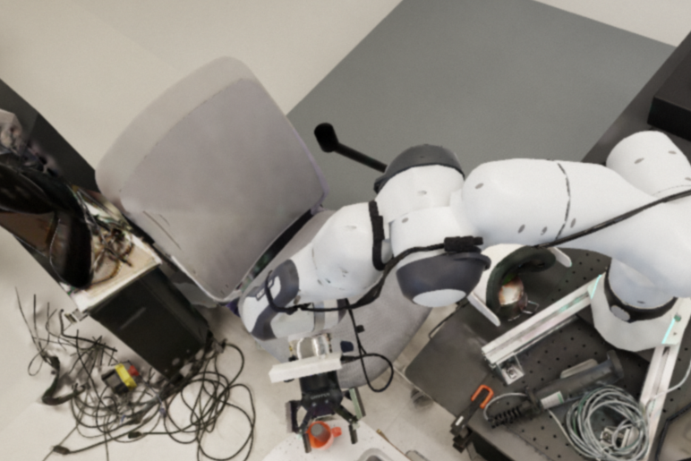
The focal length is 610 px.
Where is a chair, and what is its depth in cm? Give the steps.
Pixel: (204, 157)
Opposite edges: (162, 249), (287, 119)
Size in the image = √((287 − 162)² + (249 − 119)²) = 180 px
True size ≈ 43.3 cm
Depth = focal length × true size / size in the image = 610 × 43.3 / 180 = 146.7 cm
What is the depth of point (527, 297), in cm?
123.4
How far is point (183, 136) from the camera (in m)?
1.379
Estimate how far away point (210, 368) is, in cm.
206.9
